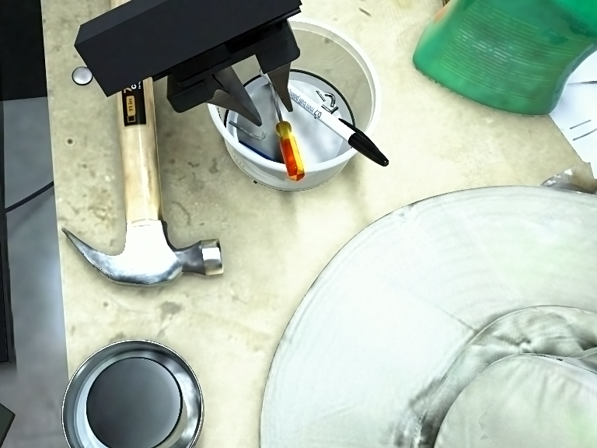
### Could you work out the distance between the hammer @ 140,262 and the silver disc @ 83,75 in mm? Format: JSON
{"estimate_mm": 157}

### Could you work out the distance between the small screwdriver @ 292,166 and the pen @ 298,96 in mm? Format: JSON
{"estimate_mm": 83}

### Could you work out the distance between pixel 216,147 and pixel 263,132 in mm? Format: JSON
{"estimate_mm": 36}

